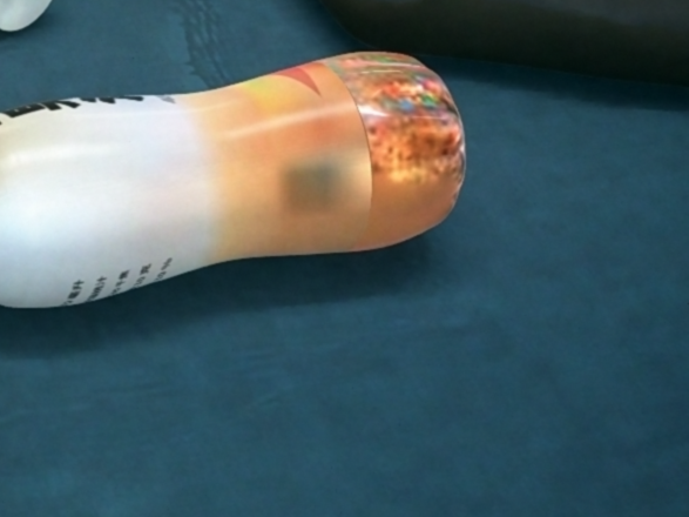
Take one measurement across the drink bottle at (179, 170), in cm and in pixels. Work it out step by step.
Physical span ≈ 5.7 cm
Opposite edges: (167, 95), (195, 268)
Apparent span = sqrt((195 - 167)^2 + (268 - 95)^2) = 175 px
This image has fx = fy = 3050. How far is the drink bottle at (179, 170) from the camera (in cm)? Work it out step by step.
Depth = focal length * physical span / apparent span = 3050 * 5.7 / 175 = 99.3 cm
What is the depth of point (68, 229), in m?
0.955
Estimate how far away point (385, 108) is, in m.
1.002
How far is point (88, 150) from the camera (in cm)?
96.2
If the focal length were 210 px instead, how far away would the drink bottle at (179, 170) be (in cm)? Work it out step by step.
Depth = focal length * physical span / apparent span = 210 * 5.7 / 175 = 6.8 cm
